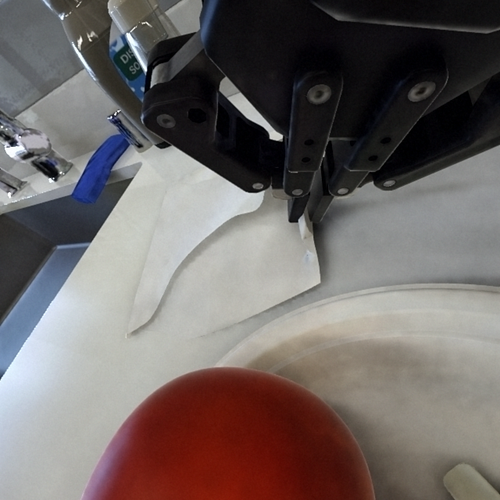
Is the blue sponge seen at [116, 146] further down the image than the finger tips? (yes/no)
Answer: No
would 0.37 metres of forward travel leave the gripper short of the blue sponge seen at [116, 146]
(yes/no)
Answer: No
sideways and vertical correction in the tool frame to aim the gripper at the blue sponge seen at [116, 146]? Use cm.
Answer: 24.5 centimetres left and 20.3 centimetres up
